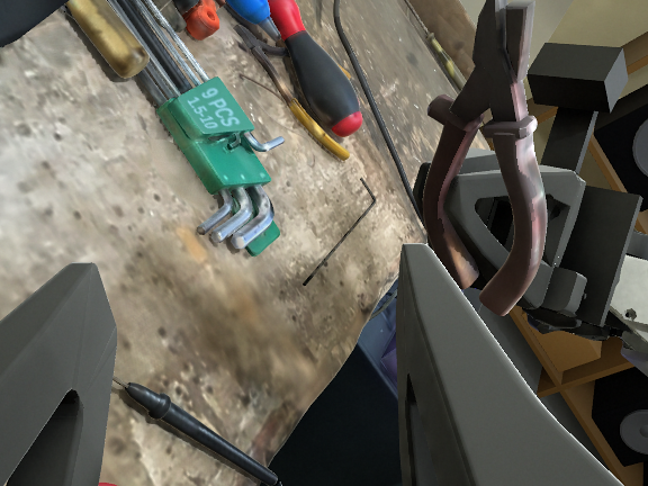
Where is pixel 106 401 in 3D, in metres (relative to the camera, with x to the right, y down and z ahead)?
(-0.027, 0.020, 0.093)

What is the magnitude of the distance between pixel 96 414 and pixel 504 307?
240 millimetres

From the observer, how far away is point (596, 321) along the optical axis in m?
0.350

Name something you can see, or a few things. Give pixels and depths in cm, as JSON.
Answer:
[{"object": "dark power cord", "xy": [365, 83], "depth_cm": 59.7}, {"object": "dark red pliers", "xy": [492, 73], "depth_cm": 26.5}, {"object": "amber small screwdriver", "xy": [113, 45], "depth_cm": 39.4}, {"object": "black test probe", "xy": [162, 406], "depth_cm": 32.6}]

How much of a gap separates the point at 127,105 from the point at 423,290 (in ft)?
1.185

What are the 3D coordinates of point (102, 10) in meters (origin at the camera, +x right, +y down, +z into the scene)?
(-0.116, -0.122, 0.393)

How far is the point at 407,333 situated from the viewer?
0.079 meters

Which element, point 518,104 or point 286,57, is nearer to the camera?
point 518,104

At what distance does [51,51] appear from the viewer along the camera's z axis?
1.248 ft

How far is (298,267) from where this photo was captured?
1.523ft

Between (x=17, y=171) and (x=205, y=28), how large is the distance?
0.180 m

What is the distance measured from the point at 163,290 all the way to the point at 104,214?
47 mm

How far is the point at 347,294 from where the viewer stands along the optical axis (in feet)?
1.616

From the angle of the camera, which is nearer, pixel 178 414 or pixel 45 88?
pixel 178 414

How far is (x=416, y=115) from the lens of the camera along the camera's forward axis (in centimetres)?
69.4

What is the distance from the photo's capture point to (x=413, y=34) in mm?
780

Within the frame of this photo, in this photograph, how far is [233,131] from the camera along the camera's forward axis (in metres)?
0.425
